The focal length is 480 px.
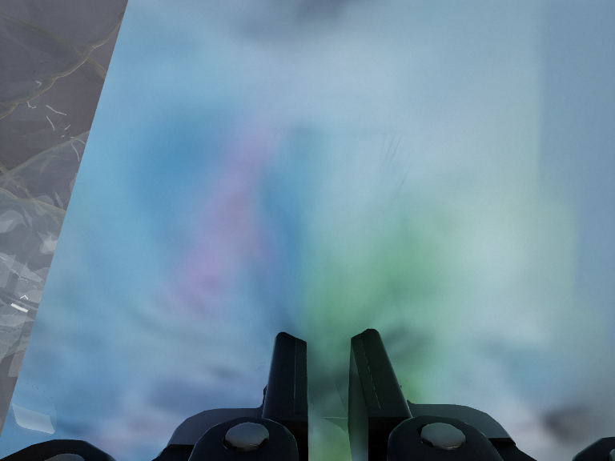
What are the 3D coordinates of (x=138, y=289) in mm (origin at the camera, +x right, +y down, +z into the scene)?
(-36, 12, 102)

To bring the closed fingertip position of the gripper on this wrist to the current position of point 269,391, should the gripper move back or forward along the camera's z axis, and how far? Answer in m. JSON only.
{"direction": "back", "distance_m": 0.028}

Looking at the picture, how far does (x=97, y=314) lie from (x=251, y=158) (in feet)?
0.163

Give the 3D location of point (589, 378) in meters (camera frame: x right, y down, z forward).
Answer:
(0.069, 0.036, 0.119)

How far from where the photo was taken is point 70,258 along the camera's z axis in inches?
3.84

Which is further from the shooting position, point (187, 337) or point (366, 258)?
point (187, 337)

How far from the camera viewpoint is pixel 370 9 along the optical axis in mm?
79

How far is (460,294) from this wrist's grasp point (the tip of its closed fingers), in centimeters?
3.4

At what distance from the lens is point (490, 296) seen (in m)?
0.106

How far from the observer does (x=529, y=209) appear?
0.097m

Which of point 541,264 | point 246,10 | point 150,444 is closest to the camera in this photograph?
point 246,10

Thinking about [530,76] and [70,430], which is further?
[70,430]

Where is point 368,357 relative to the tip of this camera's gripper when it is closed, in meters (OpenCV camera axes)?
(0.006, -0.009, -0.018)

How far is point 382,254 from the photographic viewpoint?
0.093 meters

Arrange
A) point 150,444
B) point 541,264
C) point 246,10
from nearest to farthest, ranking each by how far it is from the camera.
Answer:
point 246,10 < point 541,264 < point 150,444

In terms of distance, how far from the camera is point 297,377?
0.248ft

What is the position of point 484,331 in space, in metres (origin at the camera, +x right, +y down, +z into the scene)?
(0.040, 0.023, 0.111)

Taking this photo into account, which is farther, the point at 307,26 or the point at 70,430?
the point at 70,430

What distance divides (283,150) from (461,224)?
0.130 ft

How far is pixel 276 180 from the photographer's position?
0.086 metres

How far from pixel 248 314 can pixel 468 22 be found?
0.071 meters

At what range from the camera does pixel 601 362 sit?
116 millimetres

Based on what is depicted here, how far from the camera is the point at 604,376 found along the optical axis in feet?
0.389

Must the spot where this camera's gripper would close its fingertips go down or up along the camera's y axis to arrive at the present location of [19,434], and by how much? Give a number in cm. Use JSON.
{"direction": "down", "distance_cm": 2.0}

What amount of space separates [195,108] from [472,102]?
0.162ft

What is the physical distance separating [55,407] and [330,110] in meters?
0.096
